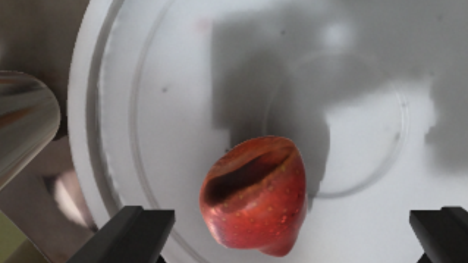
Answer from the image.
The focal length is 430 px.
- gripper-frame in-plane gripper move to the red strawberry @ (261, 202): left: 0.7cm; up: 0.2cm
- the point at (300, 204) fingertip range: 2.8cm
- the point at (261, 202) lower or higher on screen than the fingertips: higher
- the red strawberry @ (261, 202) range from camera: 12.7cm
